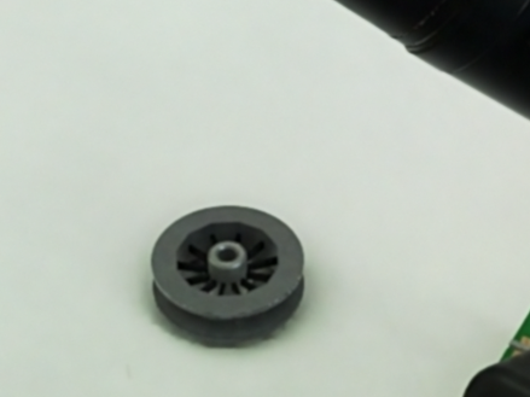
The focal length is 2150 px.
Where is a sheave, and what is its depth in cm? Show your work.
Location: (178, 304)
Endpoints: (152, 273), (302, 273)
Apparent size = 302 - 152 = 150 px
Physical size: about 6.6 cm
Distance from the camera = focal length * physical size / apparent size = 2150 * 6.6 / 150 = 94.6 cm
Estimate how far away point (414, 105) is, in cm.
104.8
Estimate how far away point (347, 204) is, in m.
1.00
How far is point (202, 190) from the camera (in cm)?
101.4
